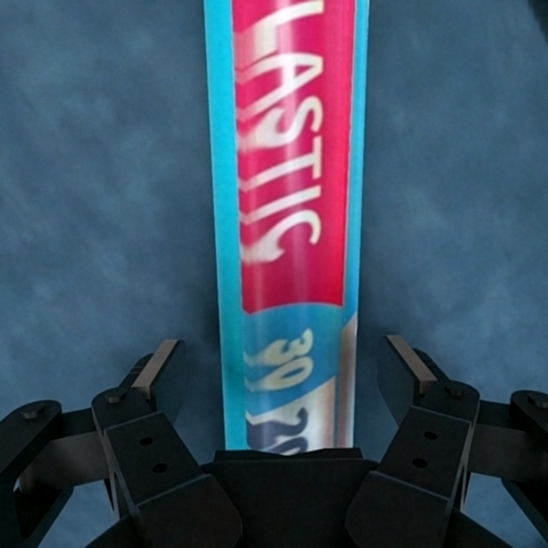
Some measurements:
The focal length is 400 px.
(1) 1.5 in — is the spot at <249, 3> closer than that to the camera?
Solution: No.
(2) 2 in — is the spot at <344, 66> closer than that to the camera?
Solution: No.
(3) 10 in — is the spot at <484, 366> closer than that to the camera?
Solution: Yes.
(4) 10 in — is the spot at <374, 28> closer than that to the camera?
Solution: Yes.
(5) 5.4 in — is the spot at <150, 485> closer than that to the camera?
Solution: Yes.
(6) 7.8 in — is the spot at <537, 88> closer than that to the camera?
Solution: Yes.
